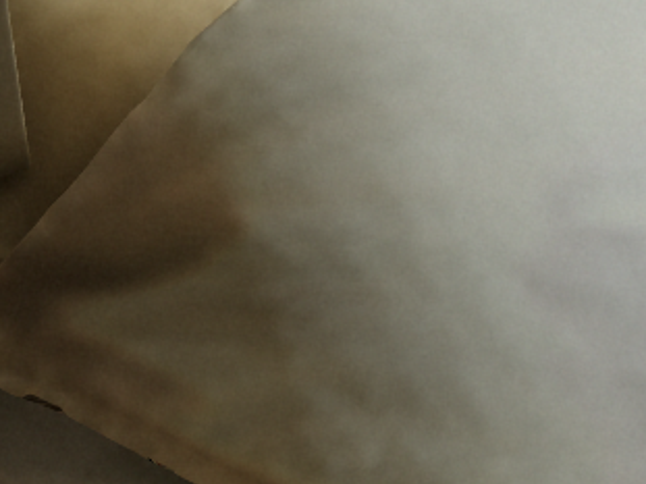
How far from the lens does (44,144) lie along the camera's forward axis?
0.651ft

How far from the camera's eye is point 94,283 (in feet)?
0.549

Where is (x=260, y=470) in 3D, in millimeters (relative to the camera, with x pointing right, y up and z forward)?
(-10, -38, 172)

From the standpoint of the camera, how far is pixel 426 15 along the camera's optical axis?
172mm

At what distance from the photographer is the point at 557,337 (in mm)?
159

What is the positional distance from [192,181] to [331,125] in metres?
0.024

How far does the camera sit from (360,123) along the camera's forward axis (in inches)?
6.59

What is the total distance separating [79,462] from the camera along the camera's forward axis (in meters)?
0.218

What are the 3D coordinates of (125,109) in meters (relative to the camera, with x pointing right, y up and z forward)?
(-0.037, 0.025, 0.205)

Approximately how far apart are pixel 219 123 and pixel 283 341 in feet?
0.123

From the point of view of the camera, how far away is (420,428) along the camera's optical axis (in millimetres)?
165

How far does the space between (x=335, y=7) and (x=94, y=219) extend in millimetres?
53

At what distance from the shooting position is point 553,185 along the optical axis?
16.0cm

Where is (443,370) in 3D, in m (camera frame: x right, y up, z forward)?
(0.019, -0.021, 0.163)

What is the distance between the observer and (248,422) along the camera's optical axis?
168 millimetres
